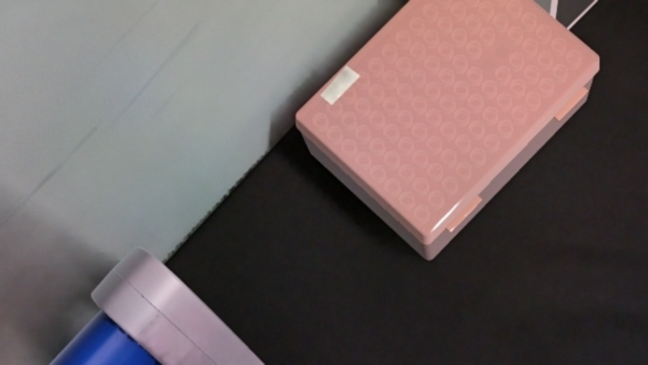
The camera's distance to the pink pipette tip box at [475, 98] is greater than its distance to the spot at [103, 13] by 175 mm.
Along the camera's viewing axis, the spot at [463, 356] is 669 mm out.
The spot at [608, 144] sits 691 mm from the camera.
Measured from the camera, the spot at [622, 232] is 678 mm away.
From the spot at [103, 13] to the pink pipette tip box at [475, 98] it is 224 mm.
